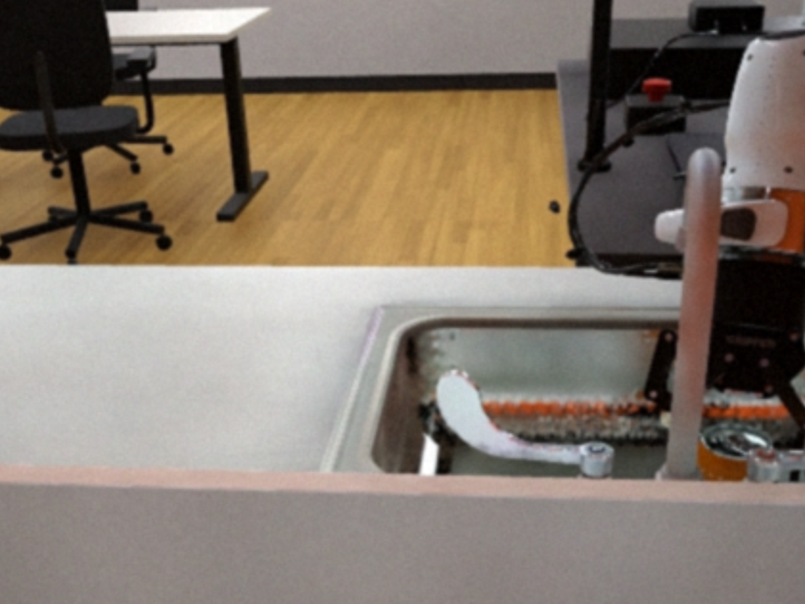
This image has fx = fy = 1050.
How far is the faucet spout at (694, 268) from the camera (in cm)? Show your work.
True size ≈ 19.3 cm
Edge pixels: (677, 473), (705, 147)
Size in pixels = √((705 - 677)² + (473 - 147)²) = 327 px
Depth = focal length × true size / size in pixels = 1050 × 19.3 / 327 = 62.0 cm
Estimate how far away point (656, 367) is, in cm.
83.7
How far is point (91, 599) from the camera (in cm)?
60.4
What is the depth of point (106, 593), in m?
0.601
